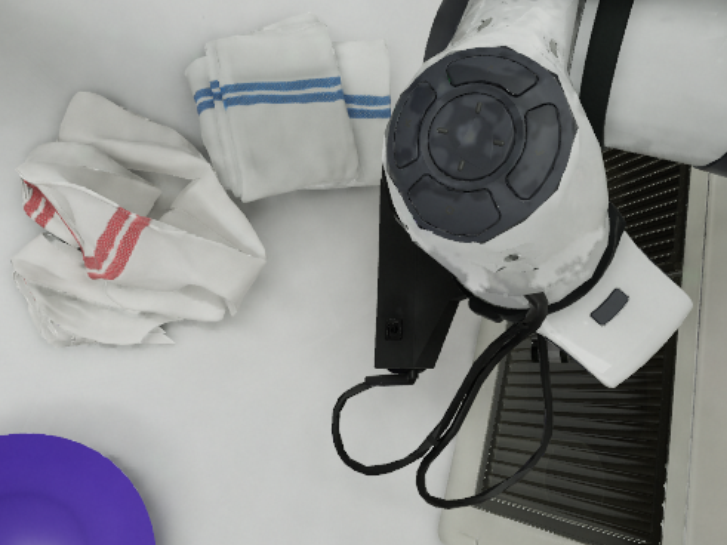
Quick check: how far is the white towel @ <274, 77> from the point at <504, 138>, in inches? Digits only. 16.3
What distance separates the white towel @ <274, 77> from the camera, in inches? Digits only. 22.4
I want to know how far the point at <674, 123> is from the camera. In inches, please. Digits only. 9.5
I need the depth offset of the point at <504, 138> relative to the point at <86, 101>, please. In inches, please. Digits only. -12.4
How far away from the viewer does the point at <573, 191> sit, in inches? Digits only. 8.3
